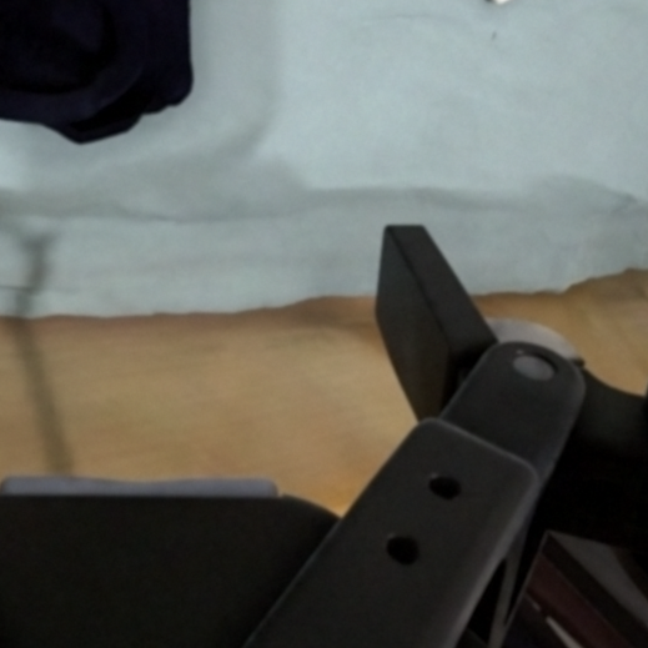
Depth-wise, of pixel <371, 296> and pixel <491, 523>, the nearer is pixel <491, 523>.
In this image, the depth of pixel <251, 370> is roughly 46 cm.
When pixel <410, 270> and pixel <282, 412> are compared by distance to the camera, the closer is pixel <410, 270>.
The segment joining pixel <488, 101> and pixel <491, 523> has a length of 53 cm.
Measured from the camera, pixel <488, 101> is 56 cm away.
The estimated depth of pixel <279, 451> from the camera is 41 cm.
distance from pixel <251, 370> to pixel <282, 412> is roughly 3 cm
